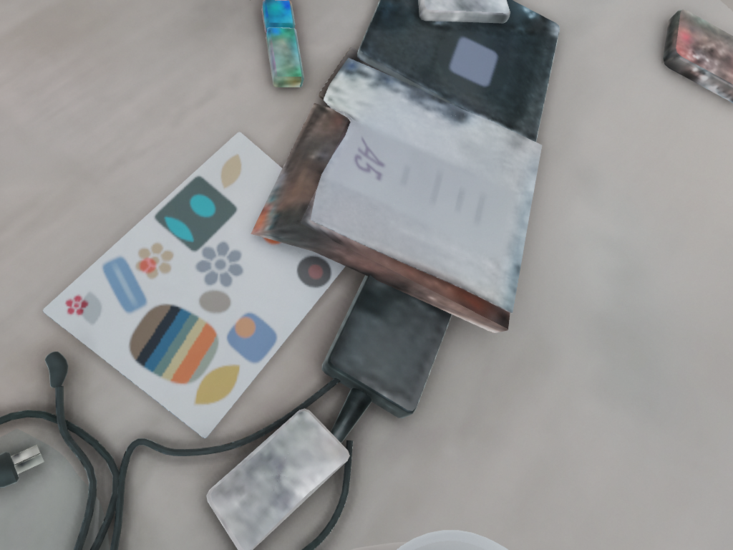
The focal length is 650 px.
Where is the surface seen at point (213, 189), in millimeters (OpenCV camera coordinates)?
(-121, -68, 518)

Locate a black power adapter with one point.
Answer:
[398,332]

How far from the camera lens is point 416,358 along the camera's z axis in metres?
0.484

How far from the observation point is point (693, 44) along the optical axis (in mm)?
688

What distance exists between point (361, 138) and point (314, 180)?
58 mm

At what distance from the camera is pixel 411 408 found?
471 millimetres

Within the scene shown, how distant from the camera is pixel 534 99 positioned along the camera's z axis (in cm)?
61.7

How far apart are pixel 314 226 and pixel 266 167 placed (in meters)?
0.074

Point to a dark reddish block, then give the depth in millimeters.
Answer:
(688,41), 688 millimeters

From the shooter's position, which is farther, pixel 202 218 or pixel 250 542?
pixel 202 218

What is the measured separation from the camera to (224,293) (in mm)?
491

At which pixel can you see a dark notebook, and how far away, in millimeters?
(475, 79), 608 millimeters

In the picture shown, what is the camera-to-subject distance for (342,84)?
0.571 metres

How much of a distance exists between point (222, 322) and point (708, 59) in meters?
0.570

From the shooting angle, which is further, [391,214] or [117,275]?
[391,214]

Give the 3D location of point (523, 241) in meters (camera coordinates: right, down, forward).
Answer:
(0.127, -0.027, 0.528)

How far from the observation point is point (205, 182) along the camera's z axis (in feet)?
1.700

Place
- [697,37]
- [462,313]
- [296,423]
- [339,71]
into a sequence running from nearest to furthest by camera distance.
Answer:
[296,423], [462,313], [339,71], [697,37]

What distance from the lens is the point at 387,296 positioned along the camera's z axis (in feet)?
1.620

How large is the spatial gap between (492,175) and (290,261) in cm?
18.9

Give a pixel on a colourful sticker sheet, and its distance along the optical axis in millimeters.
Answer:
[225, 315], 486 millimeters
